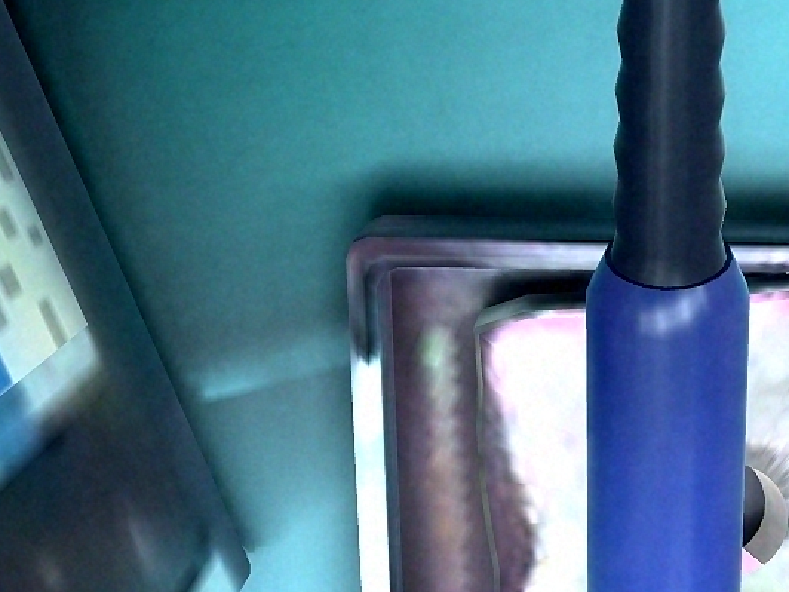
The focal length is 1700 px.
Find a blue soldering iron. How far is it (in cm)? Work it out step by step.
Position in the image: (665, 448)
Endpoints: (587, 488), (744, 488)
Span in the image = 744 − 587 = 157 px
Physical span ≈ 1.5 cm
Distance from the camera = focal length × physical span / span in the image = 1700 × 1.5 / 157 = 16.2 cm
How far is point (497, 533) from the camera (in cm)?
24.4
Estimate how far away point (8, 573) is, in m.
0.184
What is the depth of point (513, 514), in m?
0.243
